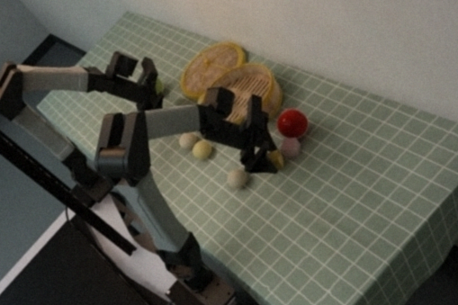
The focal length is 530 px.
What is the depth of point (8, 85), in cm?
132.9
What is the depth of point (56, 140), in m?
1.49
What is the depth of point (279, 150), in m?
1.34
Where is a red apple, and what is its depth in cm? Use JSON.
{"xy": [288, 123], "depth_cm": 127.2}
